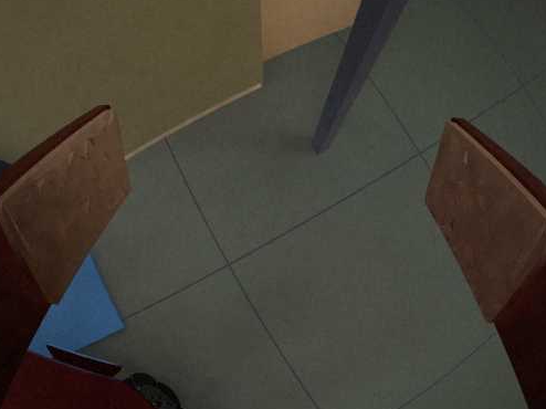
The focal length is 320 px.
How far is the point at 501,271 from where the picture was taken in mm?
42

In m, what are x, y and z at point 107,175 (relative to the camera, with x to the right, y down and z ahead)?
(-0.037, -0.006, 0.064)

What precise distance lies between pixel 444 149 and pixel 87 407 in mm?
724

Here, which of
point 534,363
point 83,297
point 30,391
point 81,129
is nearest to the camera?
point 534,363

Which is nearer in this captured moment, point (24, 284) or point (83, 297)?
point (24, 284)

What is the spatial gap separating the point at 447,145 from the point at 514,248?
0.031 meters

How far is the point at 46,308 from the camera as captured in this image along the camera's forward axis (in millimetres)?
45

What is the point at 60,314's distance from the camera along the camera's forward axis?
720 mm

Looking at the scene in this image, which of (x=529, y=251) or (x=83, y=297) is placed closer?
(x=529, y=251)

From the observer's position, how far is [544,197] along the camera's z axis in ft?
0.116

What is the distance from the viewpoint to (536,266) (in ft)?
0.112

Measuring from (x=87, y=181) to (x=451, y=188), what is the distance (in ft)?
0.249

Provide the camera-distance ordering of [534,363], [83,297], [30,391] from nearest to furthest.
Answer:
1. [534,363]
2. [30,391]
3. [83,297]

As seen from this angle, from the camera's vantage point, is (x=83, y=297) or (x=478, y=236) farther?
(x=83, y=297)

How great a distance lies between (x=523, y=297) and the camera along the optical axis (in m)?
0.037

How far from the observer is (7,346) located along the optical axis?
3.3 centimetres

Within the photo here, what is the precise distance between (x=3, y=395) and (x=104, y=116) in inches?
2.26

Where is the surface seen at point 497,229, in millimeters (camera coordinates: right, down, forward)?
(37, 5, 44)

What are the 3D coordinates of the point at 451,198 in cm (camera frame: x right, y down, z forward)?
(3.8, -0.1, 6.0)

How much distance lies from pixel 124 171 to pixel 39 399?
766mm

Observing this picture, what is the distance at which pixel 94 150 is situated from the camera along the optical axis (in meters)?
0.058

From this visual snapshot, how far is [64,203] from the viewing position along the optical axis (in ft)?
0.160
